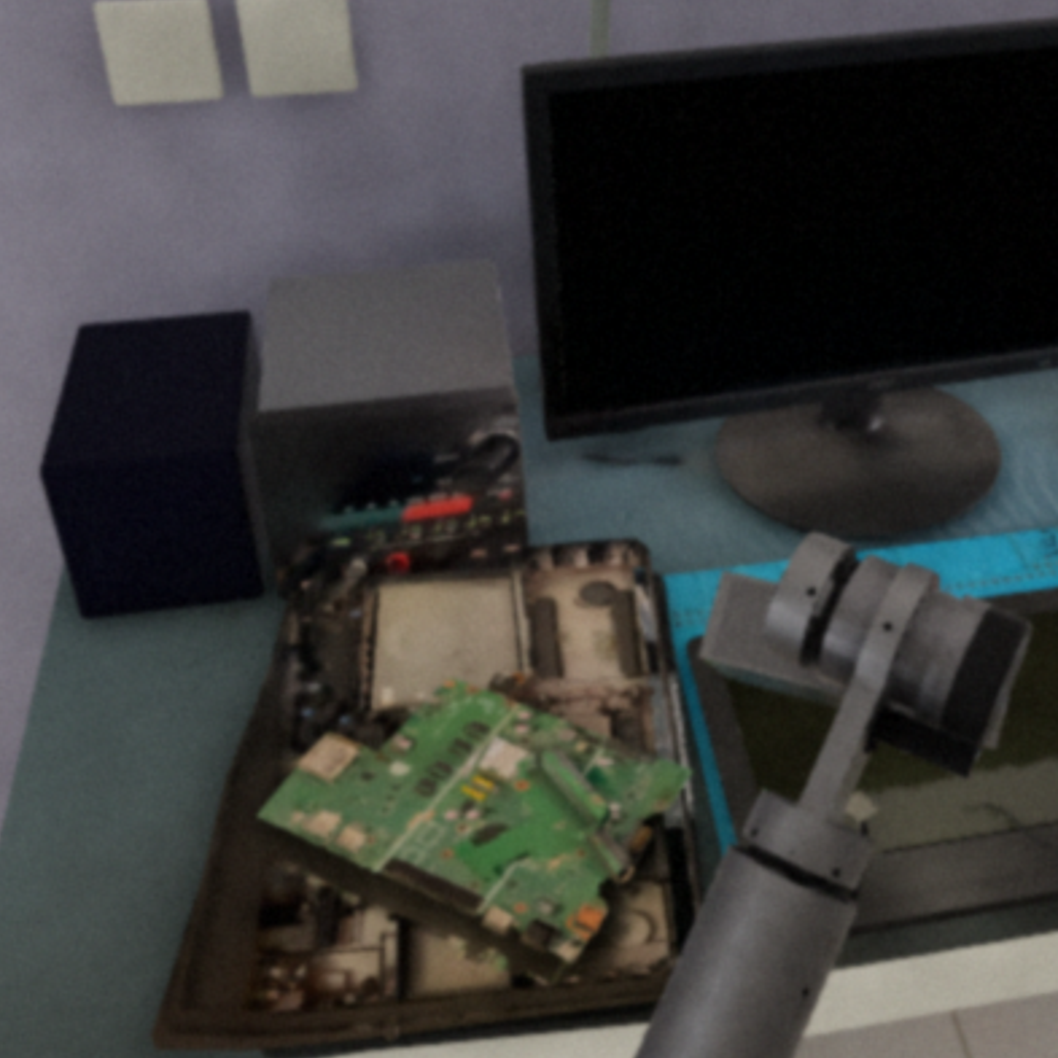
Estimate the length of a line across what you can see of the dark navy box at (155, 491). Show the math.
True size ≈ 22.2 cm
Opposite edges: (141, 320), (166, 610)
Size in pixels = √((166 - 141)² + (610 - 320)²) = 291 px
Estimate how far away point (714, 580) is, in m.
1.139
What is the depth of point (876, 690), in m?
0.581
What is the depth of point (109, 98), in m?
1.192
